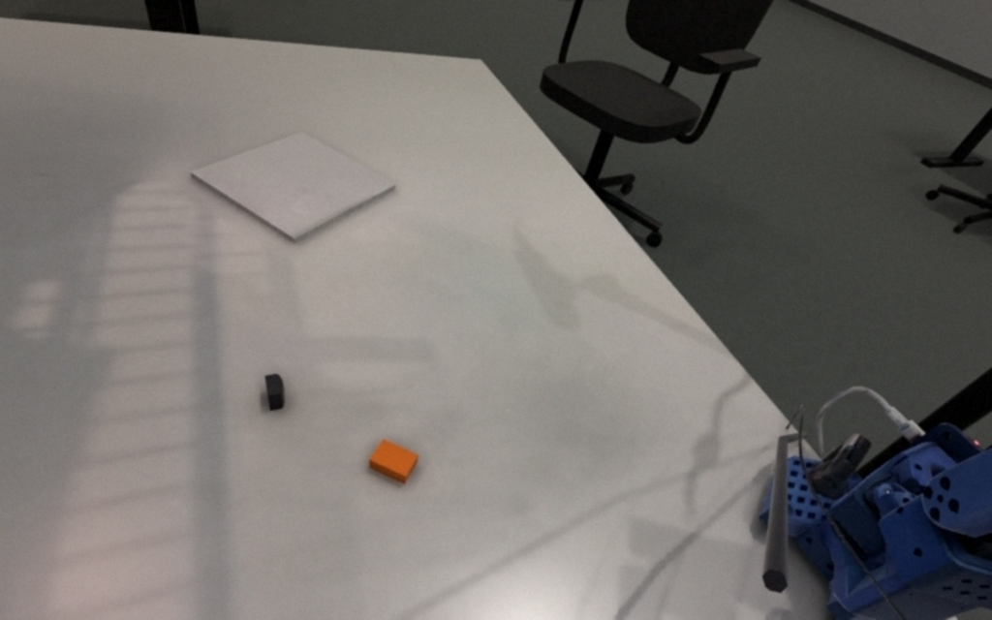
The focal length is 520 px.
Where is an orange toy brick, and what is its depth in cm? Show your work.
Pixel: (398, 456)
Opposite edges: (374, 452), (412, 470)
Size in pixels = √((412 - 374)² + (470 - 452)²) = 42 px
Real size ≈ 2.5 cm
Distance from the camera = focal length × real size / size in pixels = 520 × 2.5 / 42 = 31.0 cm
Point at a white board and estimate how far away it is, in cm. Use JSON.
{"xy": [295, 191], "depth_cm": 49.0}
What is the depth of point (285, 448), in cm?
31.1
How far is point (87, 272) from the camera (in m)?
0.377
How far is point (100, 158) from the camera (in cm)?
47.6
